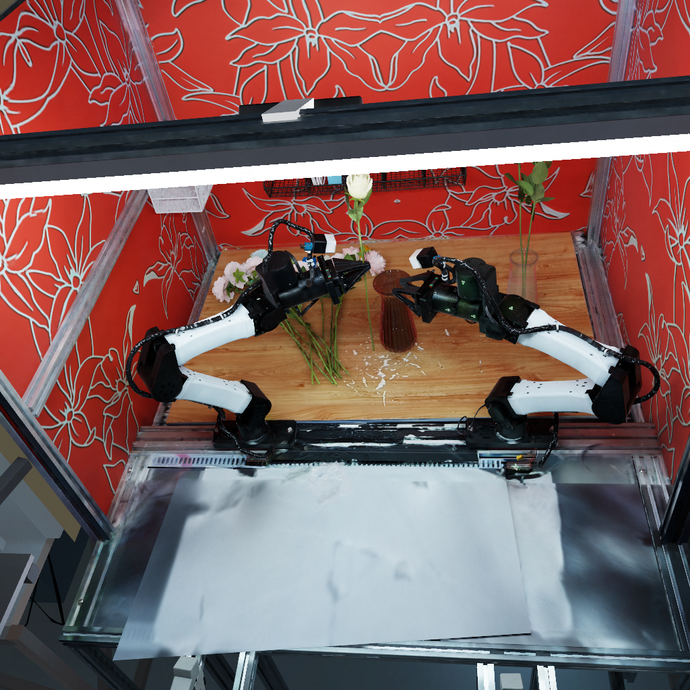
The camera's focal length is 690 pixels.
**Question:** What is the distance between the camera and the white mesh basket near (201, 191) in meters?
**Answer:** 1.79 m.

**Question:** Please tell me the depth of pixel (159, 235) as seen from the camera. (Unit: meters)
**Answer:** 1.91 m.

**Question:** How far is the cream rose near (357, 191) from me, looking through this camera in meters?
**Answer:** 1.31 m.

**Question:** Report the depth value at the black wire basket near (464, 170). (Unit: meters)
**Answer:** 1.83 m.

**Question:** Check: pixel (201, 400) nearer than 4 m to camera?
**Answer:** Yes.

